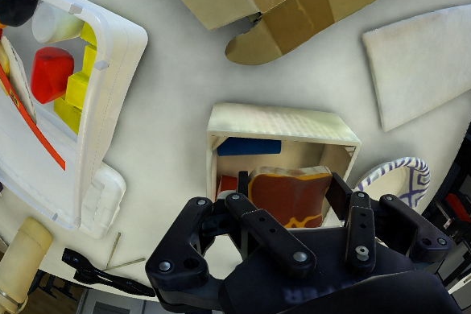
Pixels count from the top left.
How far does the white foam sheet located at column 404, row 55 sit to either side of the jaws? Report lengths in inches. right by 5.4
How far ahead of your fingertips is the white foam sheet located at column 404, row 55, counting only the way the gripper faces? Report lengths in inches. Digits only. 1.7
